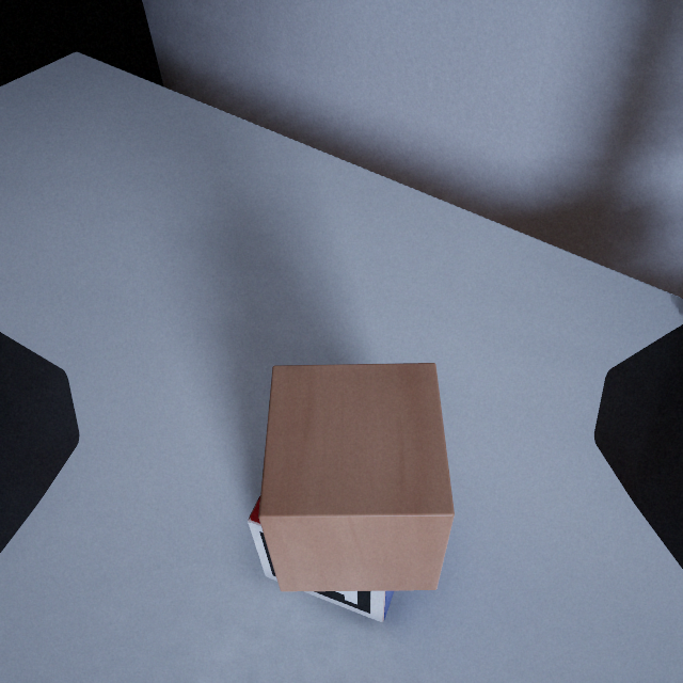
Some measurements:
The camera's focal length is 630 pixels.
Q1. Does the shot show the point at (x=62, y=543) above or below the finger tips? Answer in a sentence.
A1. In the shot, the point at (x=62, y=543) is below the finger tips.

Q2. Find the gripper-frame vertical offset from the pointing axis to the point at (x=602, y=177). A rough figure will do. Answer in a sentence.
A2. The TCP, moving up or down in the end effector's frame to center on the point at (x=602, y=177), needs to go 3 centimetres down.

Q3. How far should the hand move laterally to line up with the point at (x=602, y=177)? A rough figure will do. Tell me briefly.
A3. 17 centimetres to the right, approximately.

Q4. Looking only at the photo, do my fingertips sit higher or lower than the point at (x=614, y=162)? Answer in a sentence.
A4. The fingertips are lower in the photo.

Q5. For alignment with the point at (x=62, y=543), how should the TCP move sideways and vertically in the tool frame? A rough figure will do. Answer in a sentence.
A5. I'd say 9 centimetres to the left and 11 centimetres down.

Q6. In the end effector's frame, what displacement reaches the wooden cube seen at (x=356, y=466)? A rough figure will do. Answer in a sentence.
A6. Go 0 centimetres to the right, 3 centimetres down and 3 centimetres forward.

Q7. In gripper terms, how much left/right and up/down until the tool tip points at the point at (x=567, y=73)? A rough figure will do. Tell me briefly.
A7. About 13 centimetres to the right and 3 centimetres up.

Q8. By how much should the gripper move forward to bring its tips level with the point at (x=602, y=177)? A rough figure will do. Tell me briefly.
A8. Around 33 centimetres forward.

